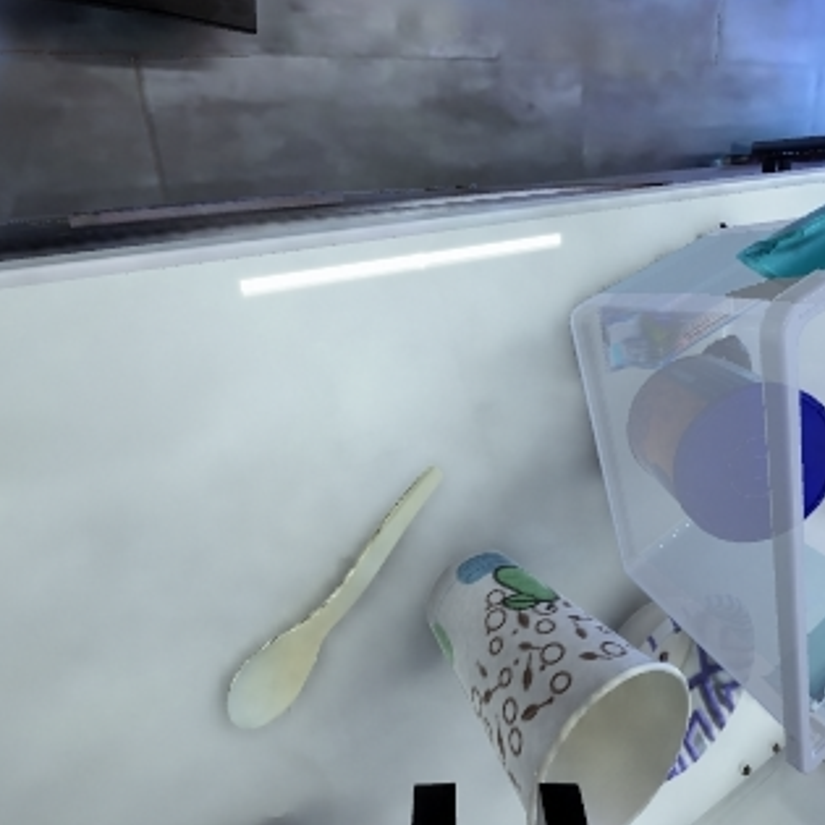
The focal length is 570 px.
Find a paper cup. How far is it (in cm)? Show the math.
Position in the image: (629, 734)
Edges: (482, 725), (638, 651)
Span in pixels = √((638 − 482)² + (725 − 651)²) = 173 px
Real span ≈ 7.6 cm
Depth = focal length × real span / span in pixels = 570 × 7.6 / 173 = 25.0 cm
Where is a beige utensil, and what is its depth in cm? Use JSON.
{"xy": [273, 692], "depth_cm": 27.4}
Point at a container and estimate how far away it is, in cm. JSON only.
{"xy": [695, 483], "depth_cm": 27.2}
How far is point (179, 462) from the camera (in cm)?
23.1
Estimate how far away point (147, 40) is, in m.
0.897
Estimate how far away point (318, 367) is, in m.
0.250
